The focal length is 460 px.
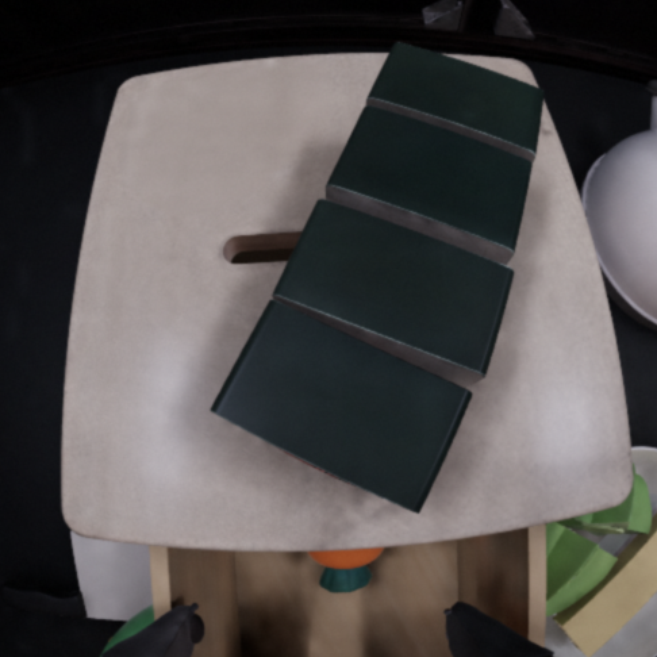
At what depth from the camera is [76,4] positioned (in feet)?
0.789

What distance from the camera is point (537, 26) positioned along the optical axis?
0.881ft

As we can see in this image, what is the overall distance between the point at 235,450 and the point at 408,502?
5.1 cm

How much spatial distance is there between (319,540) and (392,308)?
0.058 meters

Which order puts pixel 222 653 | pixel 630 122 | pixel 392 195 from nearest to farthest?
pixel 392 195, pixel 222 653, pixel 630 122

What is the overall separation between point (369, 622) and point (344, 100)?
20.4 centimetres

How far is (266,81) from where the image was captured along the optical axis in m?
0.131

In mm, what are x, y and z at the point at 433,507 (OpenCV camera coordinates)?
(24, 41, 97)

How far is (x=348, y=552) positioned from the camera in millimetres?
150

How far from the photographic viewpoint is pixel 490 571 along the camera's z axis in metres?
0.135

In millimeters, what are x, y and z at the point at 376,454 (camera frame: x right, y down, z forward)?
(7, 18, 65)

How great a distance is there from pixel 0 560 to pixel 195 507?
20.2 centimetres

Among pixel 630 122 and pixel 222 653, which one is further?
pixel 630 122

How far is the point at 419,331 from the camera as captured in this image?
2.73 inches

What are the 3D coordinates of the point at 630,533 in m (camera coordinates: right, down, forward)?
(0.137, 0.096, 0.162)

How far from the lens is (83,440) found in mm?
102

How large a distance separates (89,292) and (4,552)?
0.197m

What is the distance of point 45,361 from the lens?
0.220 m

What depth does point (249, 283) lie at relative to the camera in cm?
11.2

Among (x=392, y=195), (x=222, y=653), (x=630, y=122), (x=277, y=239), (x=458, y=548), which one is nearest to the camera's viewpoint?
(x=392, y=195)

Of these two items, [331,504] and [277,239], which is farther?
[277,239]

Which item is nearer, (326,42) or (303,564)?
(303,564)

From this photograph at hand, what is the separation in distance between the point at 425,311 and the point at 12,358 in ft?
0.821
